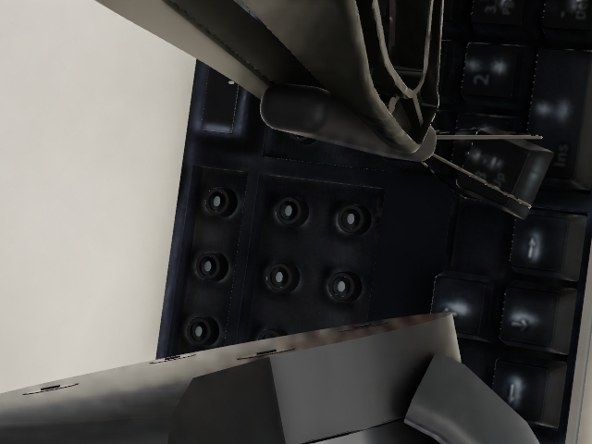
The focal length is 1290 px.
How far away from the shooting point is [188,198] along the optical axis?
0.385 meters

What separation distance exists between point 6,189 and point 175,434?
13.63 inches

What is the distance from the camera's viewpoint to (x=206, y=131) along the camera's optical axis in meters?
0.384

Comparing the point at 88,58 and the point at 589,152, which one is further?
the point at 88,58

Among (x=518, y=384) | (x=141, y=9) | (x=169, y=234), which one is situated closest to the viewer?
(x=141, y=9)

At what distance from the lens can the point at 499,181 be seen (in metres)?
0.302

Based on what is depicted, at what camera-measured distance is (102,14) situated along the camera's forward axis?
430 millimetres

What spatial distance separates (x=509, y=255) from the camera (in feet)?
1.159

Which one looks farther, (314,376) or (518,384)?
(518,384)

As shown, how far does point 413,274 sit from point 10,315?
152 mm

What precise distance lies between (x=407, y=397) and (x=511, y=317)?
210mm

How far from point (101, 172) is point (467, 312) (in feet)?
0.471

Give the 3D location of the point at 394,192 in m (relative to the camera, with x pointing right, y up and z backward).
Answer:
(0.027, 0.008, -0.360)

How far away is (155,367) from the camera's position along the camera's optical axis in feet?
0.492

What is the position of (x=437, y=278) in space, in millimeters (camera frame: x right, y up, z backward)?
(38, -15, -345)

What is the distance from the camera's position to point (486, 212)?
35.7 cm

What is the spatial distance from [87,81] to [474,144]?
6.68 inches

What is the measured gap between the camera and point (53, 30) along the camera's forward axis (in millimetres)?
438

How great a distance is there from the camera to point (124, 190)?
1.381 ft

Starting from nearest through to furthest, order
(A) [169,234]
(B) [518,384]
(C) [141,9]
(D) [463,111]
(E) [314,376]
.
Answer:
(E) [314,376] < (C) [141,9] < (B) [518,384] < (D) [463,111] < (A) [169,234]

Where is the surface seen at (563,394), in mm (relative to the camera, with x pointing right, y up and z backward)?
(70, -45, -339)

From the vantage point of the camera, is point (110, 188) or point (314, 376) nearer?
point (314, 376)

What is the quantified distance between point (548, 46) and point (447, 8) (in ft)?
0.099
